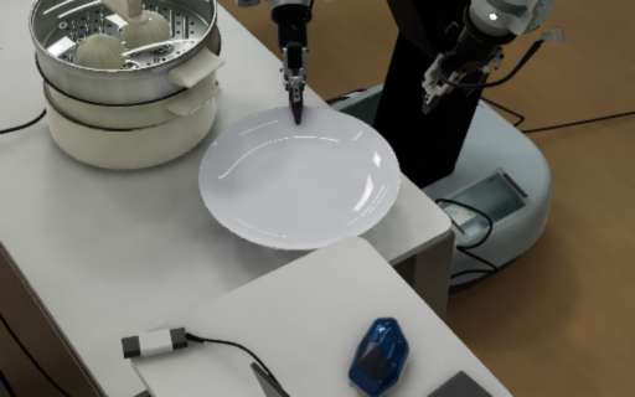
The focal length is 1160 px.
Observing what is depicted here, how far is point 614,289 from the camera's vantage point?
2676 mm

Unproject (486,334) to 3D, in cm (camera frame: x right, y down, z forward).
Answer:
(37.6, 30.2, 258.2)

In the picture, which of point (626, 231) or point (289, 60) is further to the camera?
point (626, 231)

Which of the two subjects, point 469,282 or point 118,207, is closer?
point 118,207

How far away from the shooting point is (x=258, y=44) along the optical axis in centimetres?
212.4

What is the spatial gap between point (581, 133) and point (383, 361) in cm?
188.7

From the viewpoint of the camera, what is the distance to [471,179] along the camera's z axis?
2.624 m

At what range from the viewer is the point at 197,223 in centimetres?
179.8

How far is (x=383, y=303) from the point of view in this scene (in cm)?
141.4

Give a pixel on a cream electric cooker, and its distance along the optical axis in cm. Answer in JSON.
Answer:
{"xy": [101, 115], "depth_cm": 180.6}

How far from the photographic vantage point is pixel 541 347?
2555mm

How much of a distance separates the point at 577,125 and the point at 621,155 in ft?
0.496

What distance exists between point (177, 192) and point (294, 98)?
24.0 centimetres

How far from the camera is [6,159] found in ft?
6.235

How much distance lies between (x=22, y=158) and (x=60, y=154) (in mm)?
60

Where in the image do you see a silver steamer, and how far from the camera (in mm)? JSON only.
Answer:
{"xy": [115, 88], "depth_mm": 1754}

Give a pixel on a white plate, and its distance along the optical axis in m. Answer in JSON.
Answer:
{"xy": [297, 176], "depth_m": 1.803}

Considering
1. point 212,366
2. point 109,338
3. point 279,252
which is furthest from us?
point 279,252

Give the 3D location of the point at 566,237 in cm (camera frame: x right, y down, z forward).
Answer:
(59.7, 9.4, 279.3)

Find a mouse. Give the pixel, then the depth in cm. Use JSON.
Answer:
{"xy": [380, 344], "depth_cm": 132.9}

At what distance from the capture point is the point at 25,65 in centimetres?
207.7
